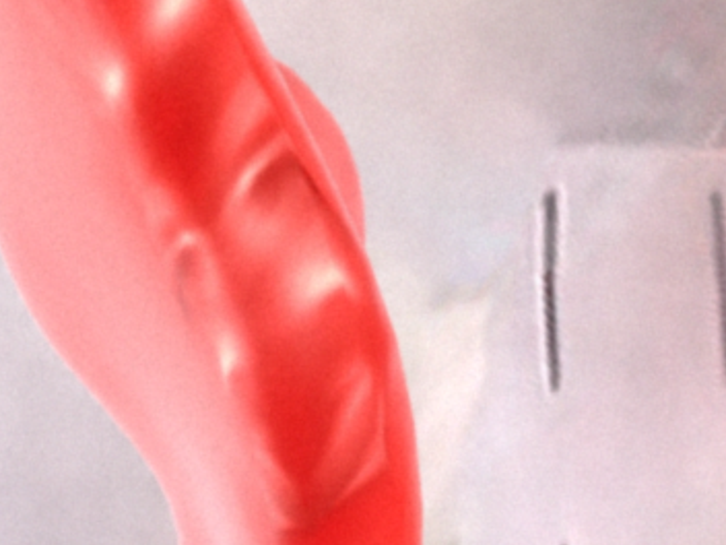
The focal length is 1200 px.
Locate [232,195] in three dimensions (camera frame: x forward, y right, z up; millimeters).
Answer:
(113, -12, 7)

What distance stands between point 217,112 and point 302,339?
0.02 metres

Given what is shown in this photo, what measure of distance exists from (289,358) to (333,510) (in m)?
0.02

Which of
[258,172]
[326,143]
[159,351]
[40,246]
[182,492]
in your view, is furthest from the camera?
[326,143]

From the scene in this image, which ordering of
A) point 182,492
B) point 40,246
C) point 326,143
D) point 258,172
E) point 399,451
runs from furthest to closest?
point 326,143 > point 182,492 > point 40,246 > point 399,451 > point 258,172

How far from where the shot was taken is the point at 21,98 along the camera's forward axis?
140 mm

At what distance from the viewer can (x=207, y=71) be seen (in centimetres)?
10.4

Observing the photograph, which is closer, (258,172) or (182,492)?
(258,172)

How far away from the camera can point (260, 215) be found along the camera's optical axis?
0.372ft

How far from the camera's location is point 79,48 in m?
0.11

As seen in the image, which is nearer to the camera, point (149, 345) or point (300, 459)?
point (300, 459)

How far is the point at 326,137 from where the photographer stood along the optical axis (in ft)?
1.35

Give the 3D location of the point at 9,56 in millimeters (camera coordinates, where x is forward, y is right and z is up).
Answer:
(133, -39, 24)

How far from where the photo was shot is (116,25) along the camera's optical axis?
0.10 meters

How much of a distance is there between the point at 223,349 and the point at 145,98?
0.106ft

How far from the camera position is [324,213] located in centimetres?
11.5

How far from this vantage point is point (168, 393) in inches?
6.85

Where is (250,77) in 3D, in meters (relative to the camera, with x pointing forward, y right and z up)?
(0.107, -0.010, 0.017)

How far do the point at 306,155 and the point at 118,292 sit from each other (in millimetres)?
51

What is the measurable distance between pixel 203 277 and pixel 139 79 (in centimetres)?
2.5

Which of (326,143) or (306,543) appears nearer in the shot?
(306,543)

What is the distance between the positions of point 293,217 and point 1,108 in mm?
60

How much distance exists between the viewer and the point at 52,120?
0.13 m
